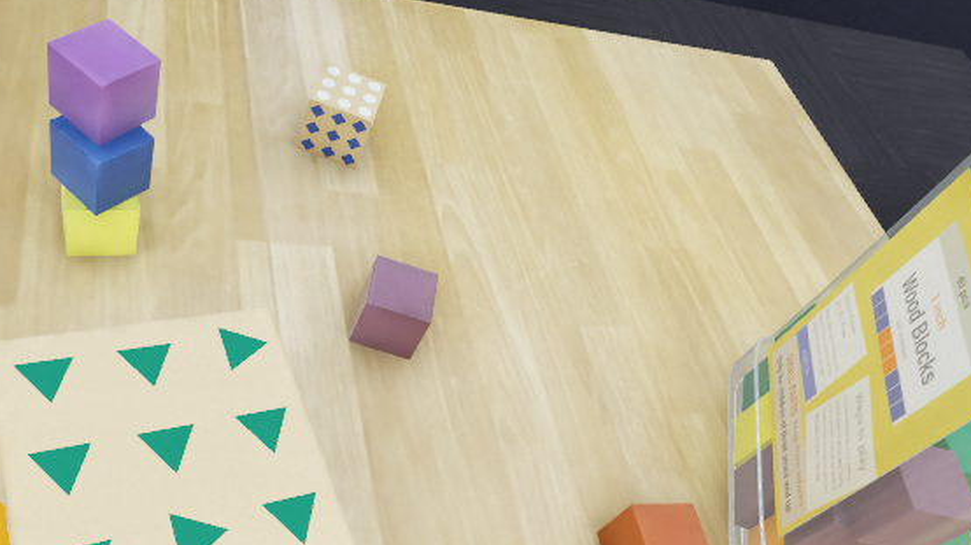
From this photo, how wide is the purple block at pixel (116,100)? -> 40 mm
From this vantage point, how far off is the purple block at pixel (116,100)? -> 270 mm
